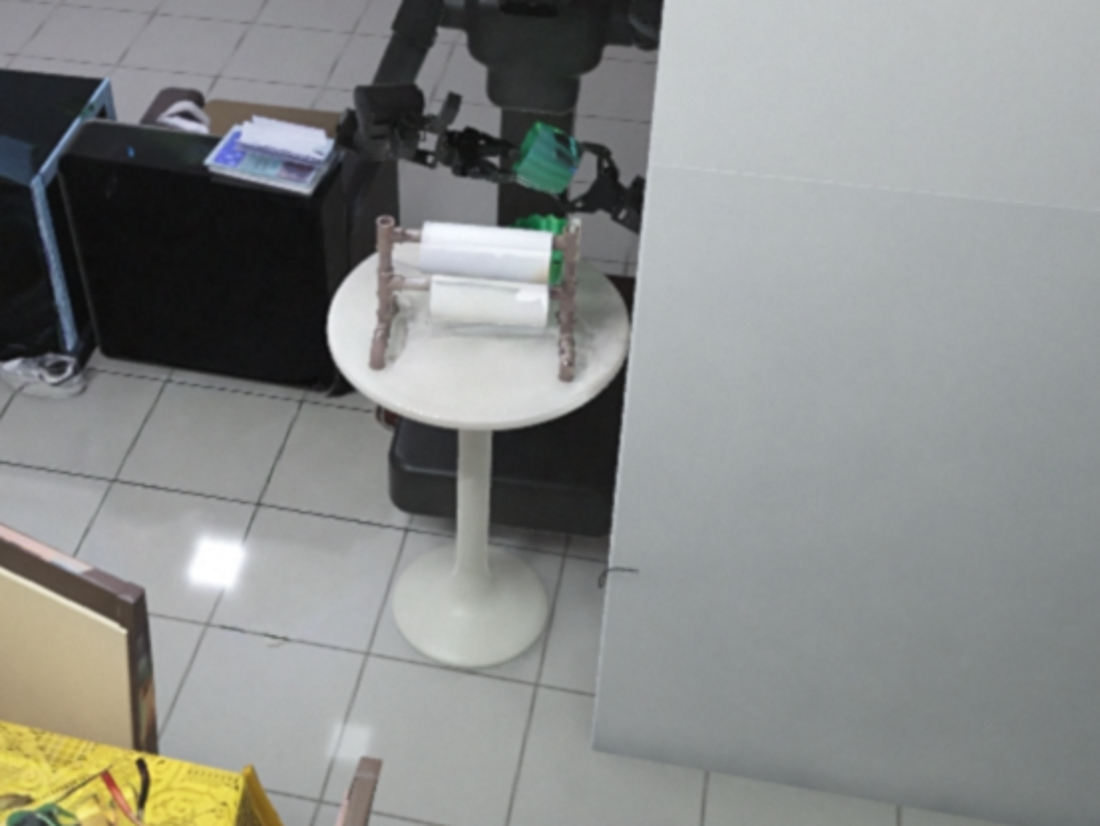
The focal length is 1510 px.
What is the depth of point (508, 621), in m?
3.540
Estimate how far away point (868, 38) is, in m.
2.085
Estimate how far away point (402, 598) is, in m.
3.619
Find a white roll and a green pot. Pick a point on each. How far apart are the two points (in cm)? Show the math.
White roll: pixel (518, 251), depth ≈ 276.7 cm
Green pot: pixel (553, 154), depth ≈ 285.9 cm
Gap in the image plane ≈ 20.6 cm
Depth gap = 285.9 - 276.7 = 9.2 cm
Total distance = sqrt(gap in the image plane^2 + depth gap^2) = sqrt(20.6^2 + 9.2^2) = 22.6 cm
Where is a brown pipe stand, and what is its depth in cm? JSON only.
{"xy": [376, 363], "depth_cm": 289.7}
